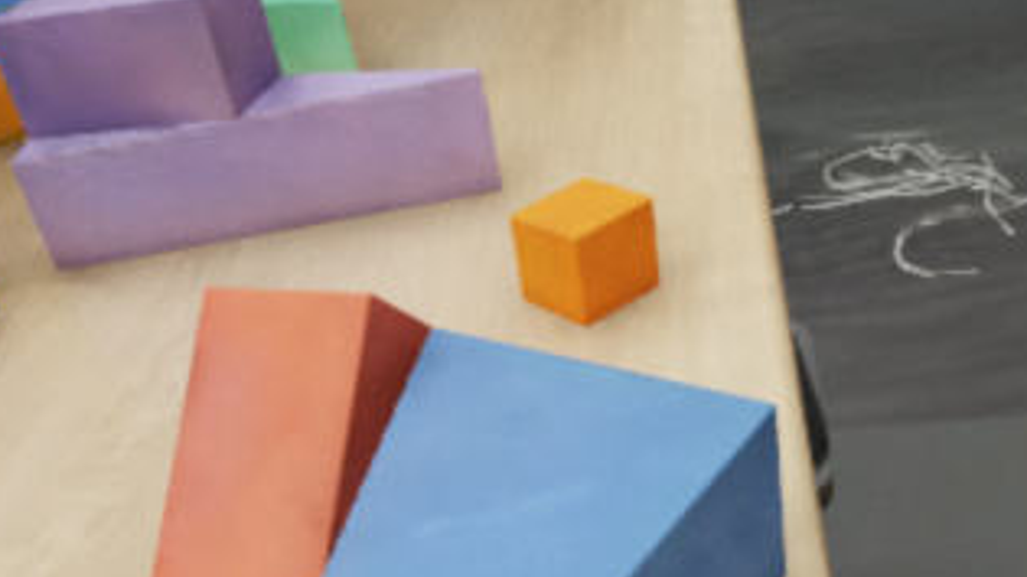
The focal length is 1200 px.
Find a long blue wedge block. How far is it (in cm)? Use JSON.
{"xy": [643, 519], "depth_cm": 17.6}
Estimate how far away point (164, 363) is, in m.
0.326
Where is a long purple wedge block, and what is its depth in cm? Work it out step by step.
Location: (295, 148)
Opposite edges: (26, 200), (488, 115)
Size in pixels = sqrt((488 - 26)^2 + (200 - 115)^2) = 470 px
Real size: about 14.7 cm
Depth = focal length * real size / size in pixels = 1200 * 14.7 / 470 = 37.5 cm
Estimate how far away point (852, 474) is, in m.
1.804
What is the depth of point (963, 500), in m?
1.708
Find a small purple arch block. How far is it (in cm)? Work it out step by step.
Location: (180, 40)
Opposite edges: (0, 74), (270, 33)
Size in pixels = sqrt((270 - 0)^2 + (74 - 33)^2) = 273 px
Real size: about 8.4 cm
Depth = focal length * real size / size in pixels = 1200 * 8.4 / 273 = 36.9 cm
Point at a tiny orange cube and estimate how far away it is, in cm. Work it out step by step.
Location: (604, 259)
Opposite edges: (576, 183), (598, 322)
Size in pixels = sqrt((598 - 576)^2 + (322 - 183)^2) = 141 px
Real size: about 3.7 cm
Depth = focal length * real size / size in pixels = 1200 * 3.7 / 141 = 31.5 cm
